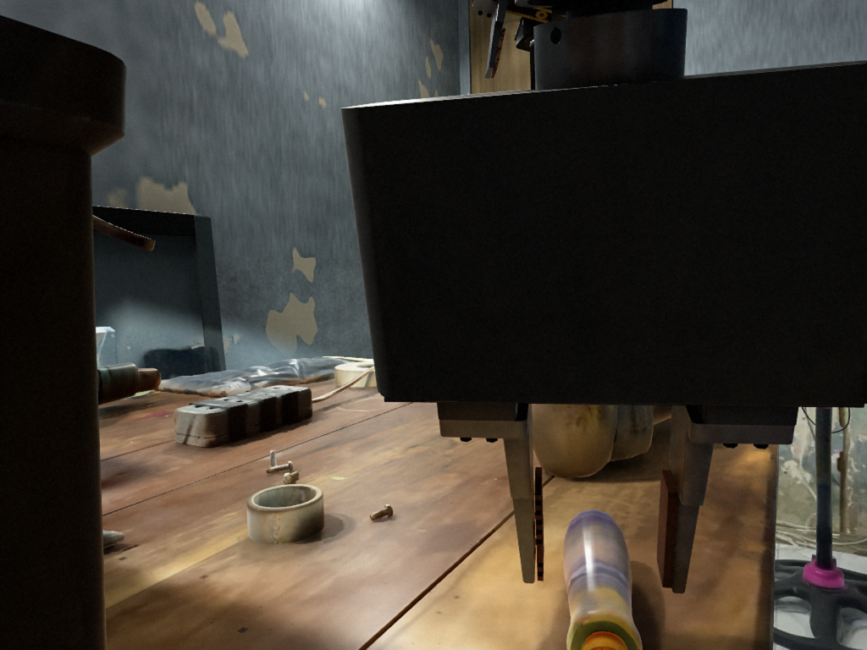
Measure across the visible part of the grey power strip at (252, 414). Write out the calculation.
Physical size: about 12.6 cm
Edges: (174, 431), (312, 401)
Size in the image = sqrt((312 - 174)^2 + (431 - 401)^2) = 141 px
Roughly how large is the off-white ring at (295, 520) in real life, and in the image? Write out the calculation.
Physical size: about 3.9 cm
Edges: (247, 516), (324, 512)
Size in the image = sqrt((324 - 247)^2 + (516 - 512)^2) = 77 px
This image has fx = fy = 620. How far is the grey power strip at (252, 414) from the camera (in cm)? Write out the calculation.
Depth = focal length * physical size / size in the image = 620 * 12.6 / 141 = 55.4 cm
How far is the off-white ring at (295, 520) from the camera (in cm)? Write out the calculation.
Depth = focal length * physical size / size in the image = 620 * 3.9 / 77 = 31.4 cm
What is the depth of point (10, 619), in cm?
15.1
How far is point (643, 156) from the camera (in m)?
0.146
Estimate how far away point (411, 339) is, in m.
0.175
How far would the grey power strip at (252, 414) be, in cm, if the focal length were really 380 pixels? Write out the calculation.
Depth = focal length * physical size / size in the image = 380 * 12.6 / 141 = 34.0 cm
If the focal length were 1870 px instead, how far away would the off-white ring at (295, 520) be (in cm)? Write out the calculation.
Depth = focal length * physical size / size in the image = 1870 * 3.9 / 77 = 94.7 cm
